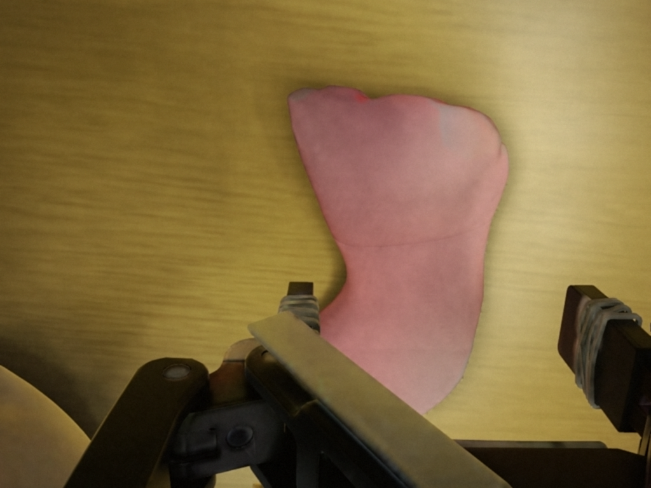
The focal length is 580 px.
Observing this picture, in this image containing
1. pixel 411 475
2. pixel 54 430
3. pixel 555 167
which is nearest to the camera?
pixel 411 475

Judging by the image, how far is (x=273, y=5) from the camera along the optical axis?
0.675 ft

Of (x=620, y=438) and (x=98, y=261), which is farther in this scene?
(x=620, y=438)

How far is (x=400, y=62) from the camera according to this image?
213 millimetres

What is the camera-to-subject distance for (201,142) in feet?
0.73

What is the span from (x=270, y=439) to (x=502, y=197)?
5.99 inches

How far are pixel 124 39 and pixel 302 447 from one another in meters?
0.17

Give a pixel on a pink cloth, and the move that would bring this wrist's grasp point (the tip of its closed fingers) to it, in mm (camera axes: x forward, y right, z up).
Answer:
[399,181], offset (24, -7, 39)

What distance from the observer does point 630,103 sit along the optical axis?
0.718 feet

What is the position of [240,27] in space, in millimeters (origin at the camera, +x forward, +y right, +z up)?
(208, -30, 78)

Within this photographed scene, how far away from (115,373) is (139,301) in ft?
0.12

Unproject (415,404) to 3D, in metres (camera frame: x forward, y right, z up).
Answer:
(0.241, 0.037, -0.067)

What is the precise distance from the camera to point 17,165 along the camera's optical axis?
0.732ft

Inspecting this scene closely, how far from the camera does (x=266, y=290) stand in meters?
0.24

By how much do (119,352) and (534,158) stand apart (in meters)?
0.19

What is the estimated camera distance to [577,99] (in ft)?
0.72

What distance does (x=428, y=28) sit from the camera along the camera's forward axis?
209 millimetres

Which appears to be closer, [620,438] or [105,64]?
[105,64]
